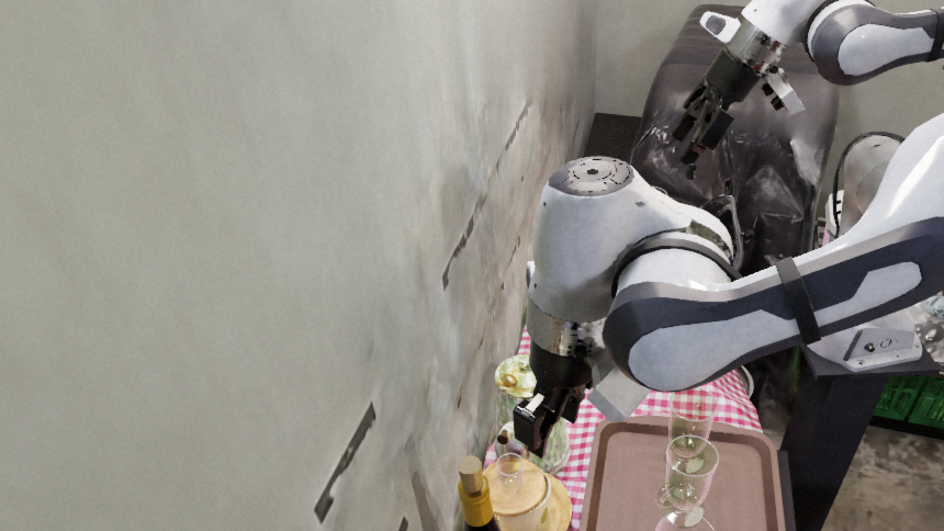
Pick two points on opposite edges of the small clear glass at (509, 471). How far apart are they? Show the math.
Real size ≈ 6.1 cm
Edges: (509, 453), (509, 495)
Size in the image = 495 - 453 = 42 px
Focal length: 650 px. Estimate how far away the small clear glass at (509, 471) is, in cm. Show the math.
Distance = focal length · real size / size in the image = 650 · 6.1 / 42 = 94.4 cm
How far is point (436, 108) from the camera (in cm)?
70.9
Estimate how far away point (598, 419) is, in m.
1.165
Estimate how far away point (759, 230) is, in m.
1.634
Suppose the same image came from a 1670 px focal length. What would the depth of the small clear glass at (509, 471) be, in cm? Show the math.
Distance = focal length · real size / size in the image = 1670 · 6.1 / 42 = 242.5 cm
